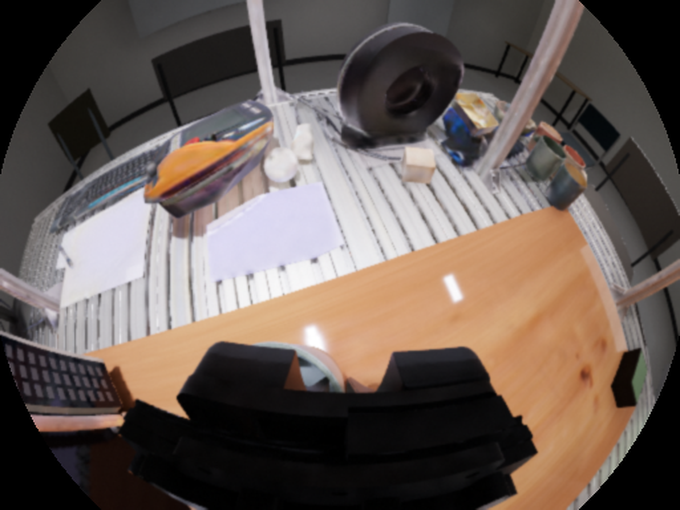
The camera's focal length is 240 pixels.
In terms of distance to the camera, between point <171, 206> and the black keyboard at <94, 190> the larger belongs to the black keyboard at <94, 190>.
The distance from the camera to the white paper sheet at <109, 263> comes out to 29.6 centimeters.
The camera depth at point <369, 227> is 35.6 centimeters.
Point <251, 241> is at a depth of 32.4 centimeters.
